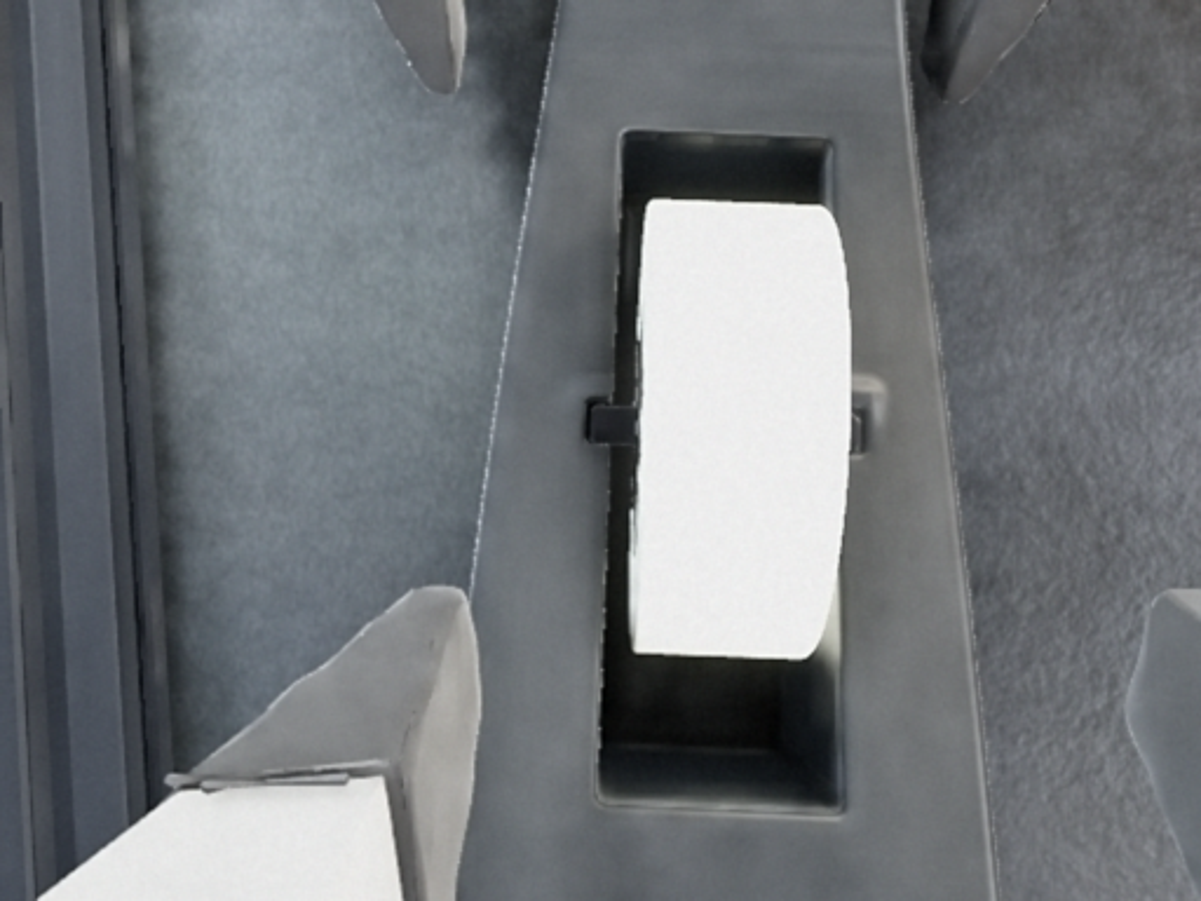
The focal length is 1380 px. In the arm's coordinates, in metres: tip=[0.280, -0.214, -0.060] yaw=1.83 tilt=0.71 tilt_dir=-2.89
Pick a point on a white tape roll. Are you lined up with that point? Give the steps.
White tape roll: pixel (751, 554)
Going straight down, the gripper lands at: (760, 612)
Gap right in the image ≈ -0.002 m
Gap up in the image ≈ 0.006 m
Image right, in the arm's axes = (cos(yaw), sin(yaw)) = (cos(1.83), sin(1.83)) = (-0.256, 0.967)
Image up, in the arm's axes = (-sin(yaw), cos(yaw)) = (-0.967, -0.256)
Move = gap right * image right + gap up * image up = -0.002 * (-0.256, 0.967) + 0.006 * (-0.967, -0.256) = (-0.005, -0.003) m
Goal = tip + move = (0.280, -0.214) + (-0.005, -0.003) = (0.275, -0.217) m
Length of the move = sqrt((-0.005)^2 + (-0.003)^2) = 0.006 m
Lined up (within 0.02 m)? 0.006 < 0.02, so yes
